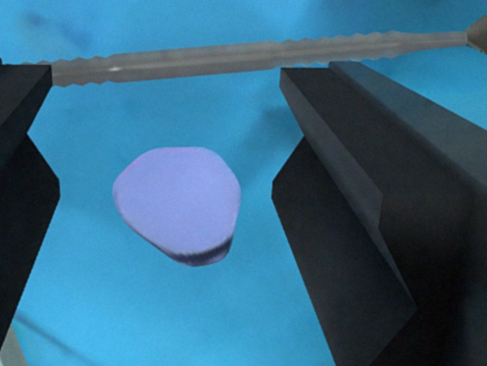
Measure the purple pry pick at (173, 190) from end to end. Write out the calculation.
Actual span ≈ 2.1 cm
Opposite edges: (133, 161), (233, 234)
Apparent span = sqrt((233 - 133)^2 + (234 - 161)^2) = 124 px
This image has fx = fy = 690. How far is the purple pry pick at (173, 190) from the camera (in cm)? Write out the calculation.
Distance from the camera = focal length * actual span / apparent span = 690 * 2.1 / 124 = 11.7 cm
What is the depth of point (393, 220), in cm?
5.6
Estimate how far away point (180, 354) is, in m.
0.124
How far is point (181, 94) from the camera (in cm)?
12.2
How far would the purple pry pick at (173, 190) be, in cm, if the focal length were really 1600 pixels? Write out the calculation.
Distance from the camera = focal length * actual span / apparent span = 1600 * 2.1 / 124 = 27.1 cm
